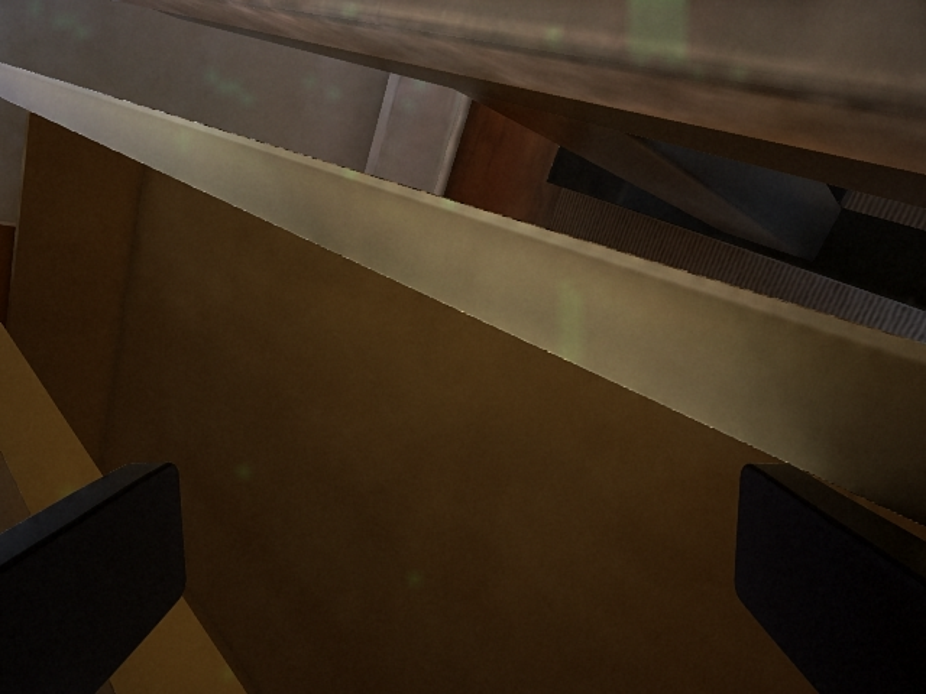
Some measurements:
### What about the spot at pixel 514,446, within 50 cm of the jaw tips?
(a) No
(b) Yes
(b)

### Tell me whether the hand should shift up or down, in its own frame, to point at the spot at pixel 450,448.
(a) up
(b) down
(b)

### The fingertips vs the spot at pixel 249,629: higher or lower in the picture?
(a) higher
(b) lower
(a)

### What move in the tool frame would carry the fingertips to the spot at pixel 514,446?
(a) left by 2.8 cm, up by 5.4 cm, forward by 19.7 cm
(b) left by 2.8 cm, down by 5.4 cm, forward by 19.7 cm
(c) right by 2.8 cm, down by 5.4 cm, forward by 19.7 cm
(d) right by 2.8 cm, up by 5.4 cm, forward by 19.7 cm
(c)

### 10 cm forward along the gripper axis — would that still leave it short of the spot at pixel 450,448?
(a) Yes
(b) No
(a)

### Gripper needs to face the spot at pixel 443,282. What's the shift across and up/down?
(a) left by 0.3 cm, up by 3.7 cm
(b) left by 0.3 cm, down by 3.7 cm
(a)

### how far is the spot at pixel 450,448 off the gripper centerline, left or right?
Left by 0.7 cm.

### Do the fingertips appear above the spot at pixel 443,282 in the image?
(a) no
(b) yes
(a)

